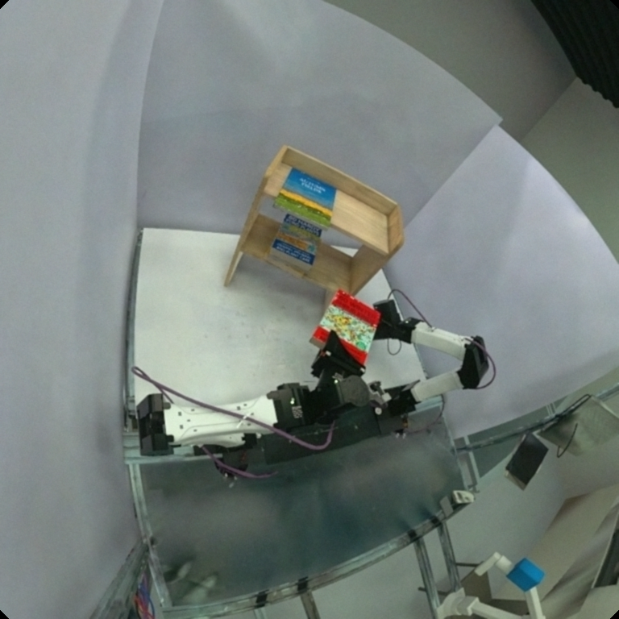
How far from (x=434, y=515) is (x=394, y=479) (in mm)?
251

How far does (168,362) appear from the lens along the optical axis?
79.6 cm

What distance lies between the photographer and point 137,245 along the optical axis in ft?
3.19

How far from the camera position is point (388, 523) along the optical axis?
78.3 centimetres

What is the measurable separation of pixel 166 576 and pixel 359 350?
0.78m

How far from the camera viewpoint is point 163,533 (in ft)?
1.78

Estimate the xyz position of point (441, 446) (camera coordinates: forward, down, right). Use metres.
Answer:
(1.033, 0.552, 0.532)

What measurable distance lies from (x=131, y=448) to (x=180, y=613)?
0.48 meters

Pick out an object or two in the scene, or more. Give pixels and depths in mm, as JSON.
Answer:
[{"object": "red book", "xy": [344, 310], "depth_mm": 734}]

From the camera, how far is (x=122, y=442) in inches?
24.62

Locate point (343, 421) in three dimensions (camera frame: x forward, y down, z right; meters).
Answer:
(0.934, 0.370, 0.114)

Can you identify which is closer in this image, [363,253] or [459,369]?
[459,369]

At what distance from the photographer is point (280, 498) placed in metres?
0.72

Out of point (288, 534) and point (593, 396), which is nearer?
point (593, 396)

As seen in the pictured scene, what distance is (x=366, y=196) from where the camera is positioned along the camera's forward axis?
0.85 m

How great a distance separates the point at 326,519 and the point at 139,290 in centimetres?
92.6

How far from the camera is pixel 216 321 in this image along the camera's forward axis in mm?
936

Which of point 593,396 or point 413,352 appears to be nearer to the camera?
point 593,396
